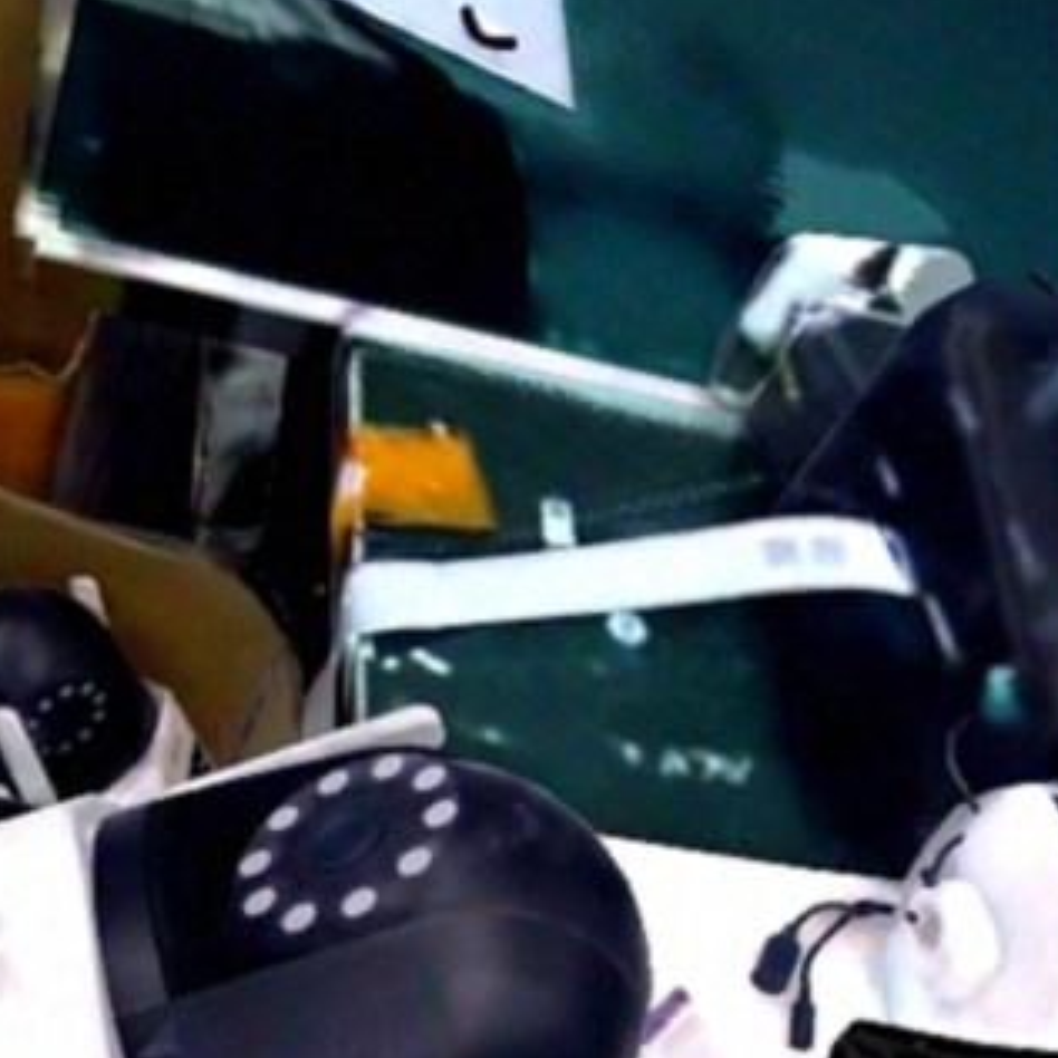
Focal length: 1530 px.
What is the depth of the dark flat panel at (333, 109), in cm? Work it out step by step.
Physical span ≈ 28.3 cm
Edges: (67, 48), (511, 150)
Span in pixels = √((511 − 67)² + (150 − 48)²) = 456 px
Depth = focal length × physical span ÷ span in pixels = 1530 × 28.3 ÷ 456 = 95.0 cm
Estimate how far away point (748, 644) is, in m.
0.813
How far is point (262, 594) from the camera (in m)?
0.883
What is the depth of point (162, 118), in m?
0.906
